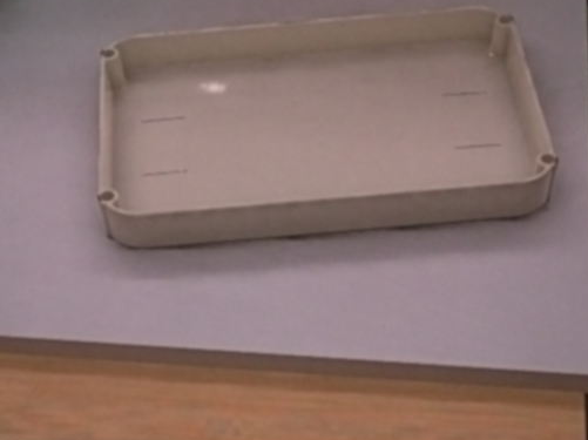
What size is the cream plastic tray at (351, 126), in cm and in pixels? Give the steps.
Real span: about 32.8 cm
Opposite edges: (99, 145), (540, 107)
Span in pixels = sqrt((540 - 99)^2 + (145 - 107)^2) = 443 px
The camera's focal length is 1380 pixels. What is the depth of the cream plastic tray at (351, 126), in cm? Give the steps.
Distance = focal length * real span / span in pixels = 1380 * 32.8 / 443 = 102.2 cm
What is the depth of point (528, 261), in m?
0.94
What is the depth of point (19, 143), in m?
1.06
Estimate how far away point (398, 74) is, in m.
1.07
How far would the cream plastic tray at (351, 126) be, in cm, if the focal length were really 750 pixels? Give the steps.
Distance = focal length * real span / span in pixels = 750 * 32.8 / 443 = 55.5 cm
